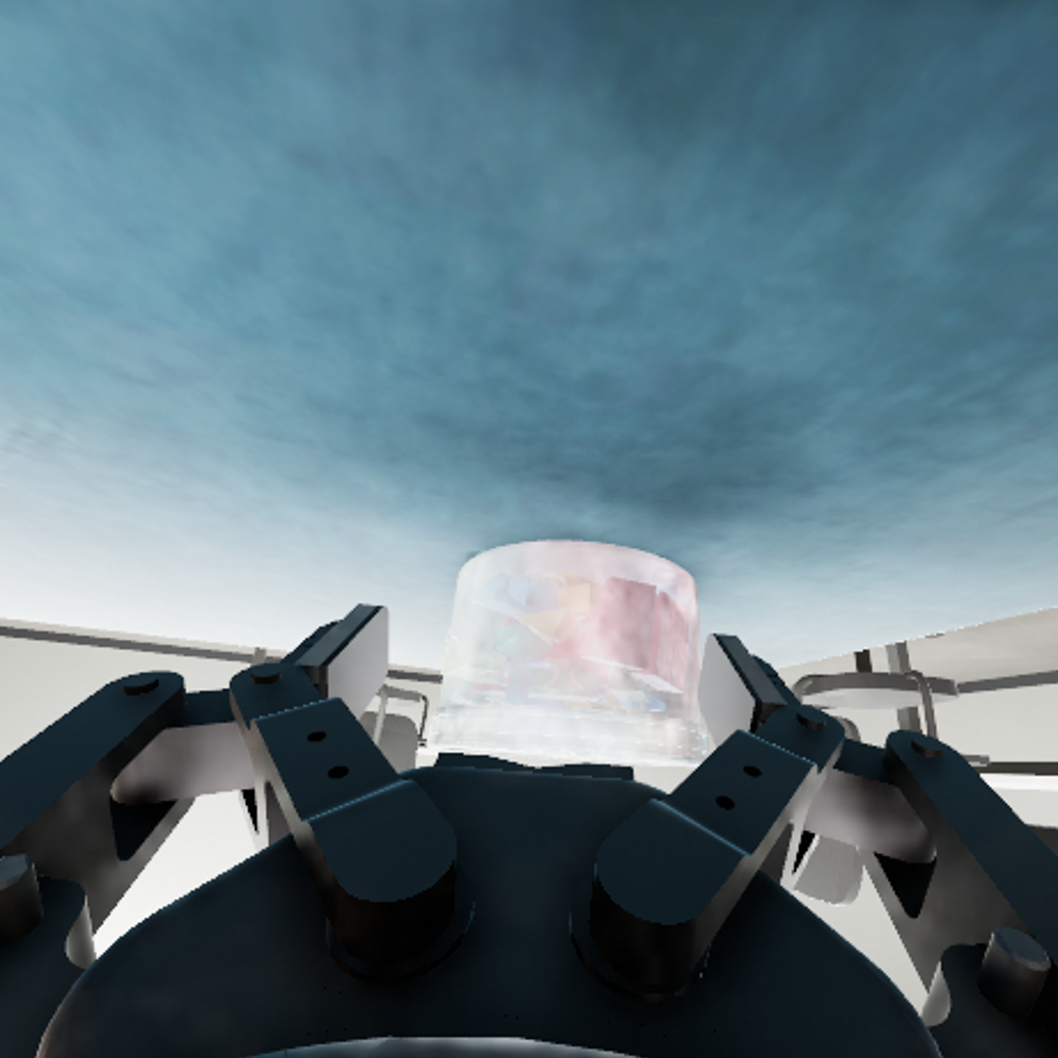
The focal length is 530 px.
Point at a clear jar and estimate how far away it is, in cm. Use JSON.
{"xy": [604, 657], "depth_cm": 16.2}
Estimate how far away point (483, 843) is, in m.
0.067
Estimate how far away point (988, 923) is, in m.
0.067
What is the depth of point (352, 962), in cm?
5.1
